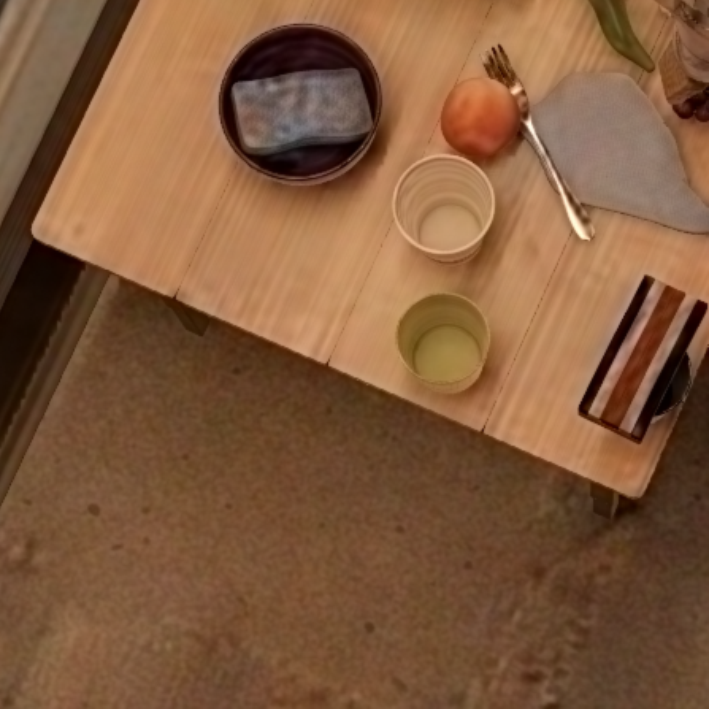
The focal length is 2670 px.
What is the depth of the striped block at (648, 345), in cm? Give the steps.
Physical size ~ 12.9 cm
Endpoints: (607, 429), (677, 289)
Size in the image = sqrt((677 - 607)**2 + (429 - 289)**2) = 157 px
Distance = focal length * physical size / size in the image = 2670 * 12.9 / 157 = 219.4 cm
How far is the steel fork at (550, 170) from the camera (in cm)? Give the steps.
Physical size ~ 18.1 cm
Endpoints: (496, 62), (586, 241)
Size in the image = sqrt((586 - 496)**2 + (241 - 62)**2) = 200 px
Distance = focal length * physical size / size in the image = 2670 * 18.1 / 200 = 241.6 cm
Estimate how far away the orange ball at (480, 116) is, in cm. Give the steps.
Physical size ~ 6.9 cm
Endpoints: (480, 77), (480, 156)
Size in the image = 156 - 77 = 79 px
Distance = focal length * physical size / size in the image = 2670 * 6.9 / 79 = 233.2 cm
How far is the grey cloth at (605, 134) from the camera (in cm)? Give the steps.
Physical size ~ 15.8 cm
Endpoints: (570, 73), (656, 223)
Size in the image = sqrt((656 - 570)**2 + (223 - 73)**2) = 173 px
Distance = focal length * physical size / size in the image = 2670 * 15.8 / 173 = 243.8 cm
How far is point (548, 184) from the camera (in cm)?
237.2
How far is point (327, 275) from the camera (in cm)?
237.4
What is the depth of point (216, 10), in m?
2.440
